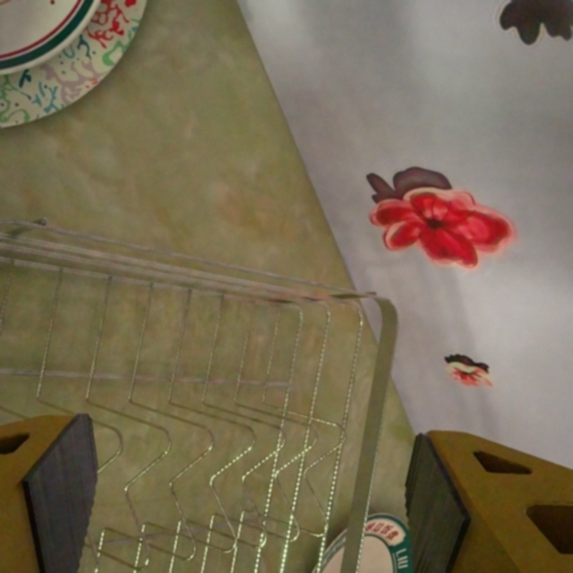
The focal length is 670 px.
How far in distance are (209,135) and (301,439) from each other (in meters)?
0.273

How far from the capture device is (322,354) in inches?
20.17

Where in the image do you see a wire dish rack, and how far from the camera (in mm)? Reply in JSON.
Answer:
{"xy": [361, 483], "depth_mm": 480}

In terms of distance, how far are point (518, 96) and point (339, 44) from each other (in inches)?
5.01

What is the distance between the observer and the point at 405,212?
51.6 cm

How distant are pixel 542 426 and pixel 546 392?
4.6 cm

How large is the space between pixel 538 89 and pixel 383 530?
18.03 inches

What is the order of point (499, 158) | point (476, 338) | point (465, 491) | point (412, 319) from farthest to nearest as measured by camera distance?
1. point (412, 319)
2. point (476, 338)
3. point (499, 158)
4. point (465, 491)

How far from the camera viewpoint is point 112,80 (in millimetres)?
428

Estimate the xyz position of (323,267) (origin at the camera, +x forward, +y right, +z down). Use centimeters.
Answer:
(58.2, 3.2, -1.7)

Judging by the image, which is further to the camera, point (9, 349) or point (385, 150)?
point (385, 150)

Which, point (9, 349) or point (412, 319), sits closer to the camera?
point (9, 349)

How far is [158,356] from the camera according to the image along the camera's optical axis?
47.7cm

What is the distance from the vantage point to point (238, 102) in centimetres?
49.8

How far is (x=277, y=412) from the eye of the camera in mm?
565

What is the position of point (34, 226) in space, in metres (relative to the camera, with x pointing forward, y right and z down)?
(0.289, -0.108, -0.026)

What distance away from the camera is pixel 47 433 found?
0.082 metres

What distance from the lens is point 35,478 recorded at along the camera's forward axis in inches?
2.81
